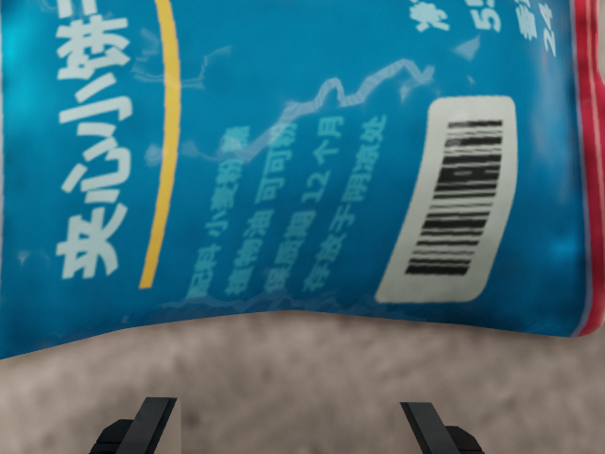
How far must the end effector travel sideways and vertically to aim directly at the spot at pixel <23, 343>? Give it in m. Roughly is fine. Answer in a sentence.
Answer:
Move 0.07 m to the left and 0.01 m up to align with the spot at pixel <23, 343>.
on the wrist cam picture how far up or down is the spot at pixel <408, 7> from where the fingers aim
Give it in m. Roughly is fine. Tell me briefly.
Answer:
A correction of 0.09 m up.
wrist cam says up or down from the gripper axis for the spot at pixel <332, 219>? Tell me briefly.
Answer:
Up, toward the spot at pixel <332, 219>.
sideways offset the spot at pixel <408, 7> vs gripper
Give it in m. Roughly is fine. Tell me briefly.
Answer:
About 0.03 m to the right, I think.
